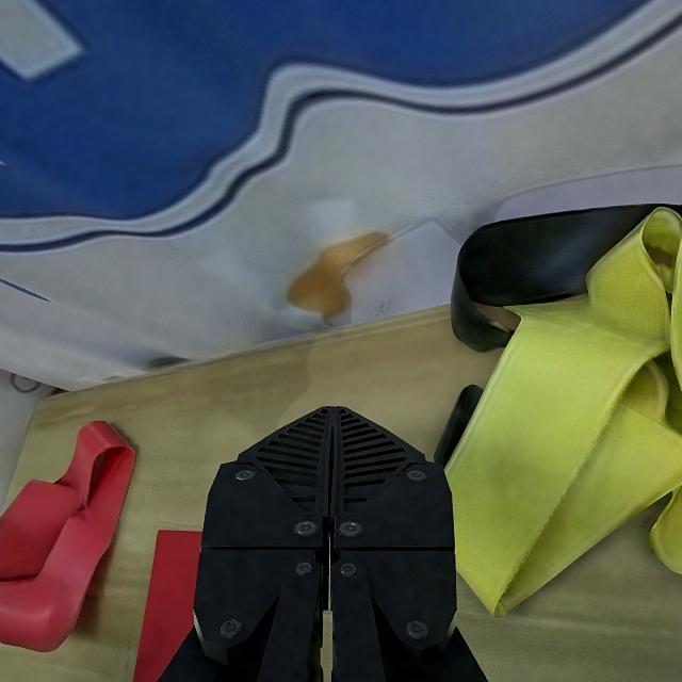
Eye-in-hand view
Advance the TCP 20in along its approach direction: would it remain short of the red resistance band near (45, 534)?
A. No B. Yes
A

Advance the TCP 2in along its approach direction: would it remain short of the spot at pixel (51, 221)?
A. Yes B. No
A

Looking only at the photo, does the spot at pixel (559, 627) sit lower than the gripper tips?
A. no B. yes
B

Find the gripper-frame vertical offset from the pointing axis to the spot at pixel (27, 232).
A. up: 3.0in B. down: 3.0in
A

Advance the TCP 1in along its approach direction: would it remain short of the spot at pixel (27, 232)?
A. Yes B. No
A

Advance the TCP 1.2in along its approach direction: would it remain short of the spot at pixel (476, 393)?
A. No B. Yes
B

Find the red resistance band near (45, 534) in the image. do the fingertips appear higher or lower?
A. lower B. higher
B

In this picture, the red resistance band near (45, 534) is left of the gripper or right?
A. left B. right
A

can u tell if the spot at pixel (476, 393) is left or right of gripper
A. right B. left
A

